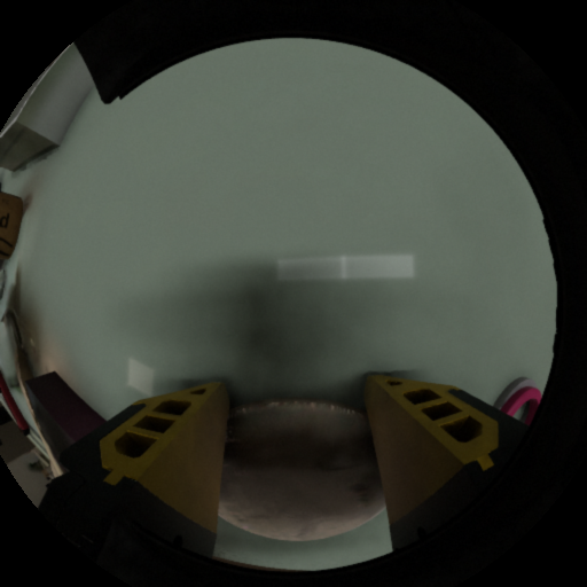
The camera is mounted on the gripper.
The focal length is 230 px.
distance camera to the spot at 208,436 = 7 centimeters
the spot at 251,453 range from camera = 8 centimeters
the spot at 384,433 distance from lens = 7 centimeters
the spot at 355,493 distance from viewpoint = 8 centimeters
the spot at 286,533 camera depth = 8 centimeters
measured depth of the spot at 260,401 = 9 centimeters
